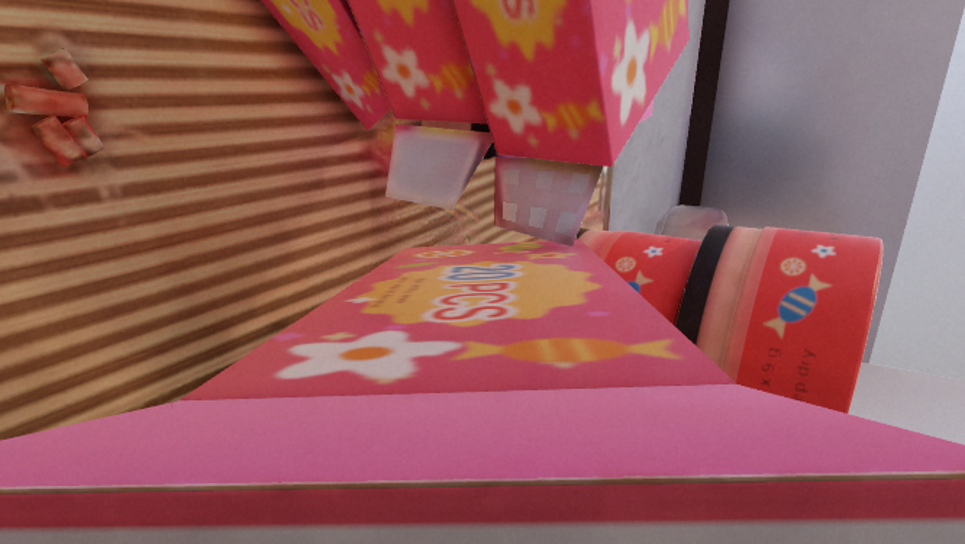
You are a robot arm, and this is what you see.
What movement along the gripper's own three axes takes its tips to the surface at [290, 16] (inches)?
2.3 to the left, 2.1 up, 8.3 forward
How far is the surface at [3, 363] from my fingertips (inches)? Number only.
6.4
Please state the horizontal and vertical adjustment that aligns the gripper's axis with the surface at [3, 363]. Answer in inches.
5.1 to the left, 1.2 down
